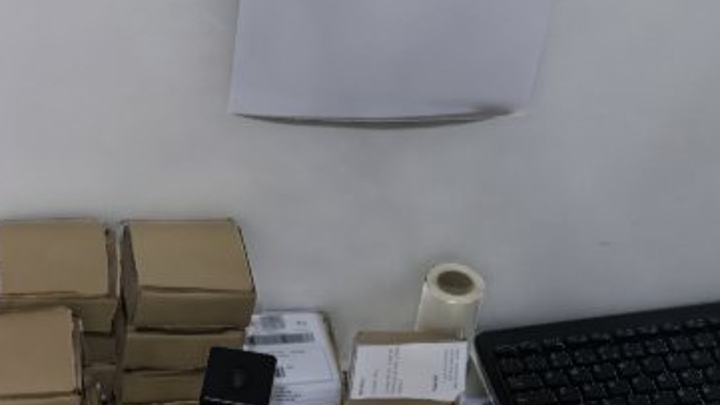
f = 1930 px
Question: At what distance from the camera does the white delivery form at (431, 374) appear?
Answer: Approx. 1.36 meters

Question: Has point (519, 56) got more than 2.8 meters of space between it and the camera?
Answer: No

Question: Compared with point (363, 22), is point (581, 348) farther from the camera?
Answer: Yes

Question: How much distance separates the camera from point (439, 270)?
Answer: Approx. 1.41 meters

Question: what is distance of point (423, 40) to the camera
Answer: Approx. 1.27 meters

